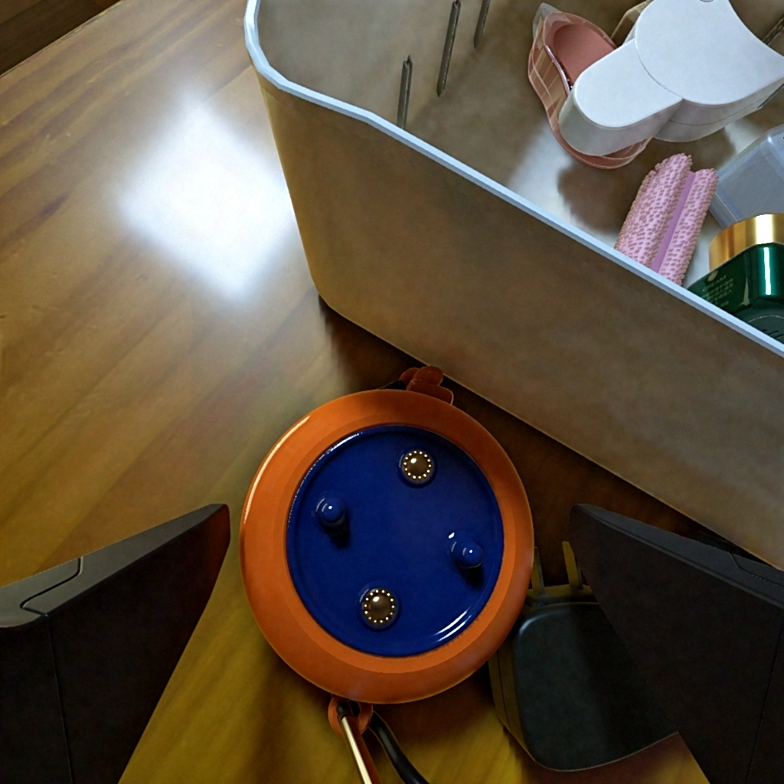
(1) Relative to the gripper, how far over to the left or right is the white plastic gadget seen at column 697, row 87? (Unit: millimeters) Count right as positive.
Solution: 117
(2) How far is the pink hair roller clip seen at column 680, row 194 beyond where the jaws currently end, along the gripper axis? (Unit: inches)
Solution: 2.9
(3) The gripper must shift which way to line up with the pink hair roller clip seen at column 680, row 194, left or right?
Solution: right
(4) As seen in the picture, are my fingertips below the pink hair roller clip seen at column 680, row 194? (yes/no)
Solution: yes
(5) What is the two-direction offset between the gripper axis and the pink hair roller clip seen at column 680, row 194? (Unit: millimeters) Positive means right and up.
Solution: [113, 97]
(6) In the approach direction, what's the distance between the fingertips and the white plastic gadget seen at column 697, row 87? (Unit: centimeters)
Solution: 7.7
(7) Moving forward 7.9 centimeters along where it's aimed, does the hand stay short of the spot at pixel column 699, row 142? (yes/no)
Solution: yes
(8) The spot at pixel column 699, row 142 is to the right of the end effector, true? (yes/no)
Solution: yes
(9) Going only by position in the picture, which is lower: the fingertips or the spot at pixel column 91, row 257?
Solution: the fingertips
